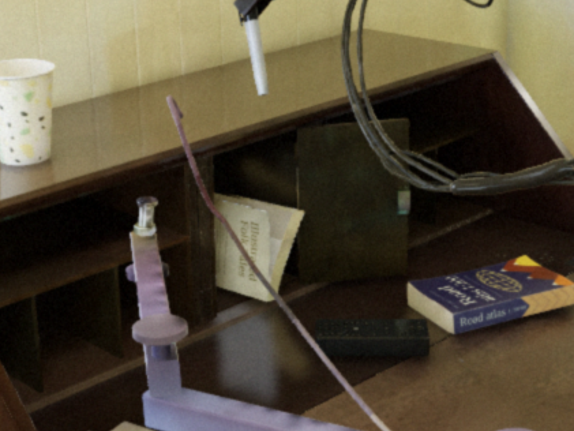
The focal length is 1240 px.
From where the picture was taken, the paperback book at pixel (x=453, y=303) is about 1.58m away.
The distance between the lens and the white speckled paper cup at pixel (x=29, y=85) is 1.39m.
The camera's distance to the small cabinet door at pixel (x=349, y=176) comes out to 1.67m.
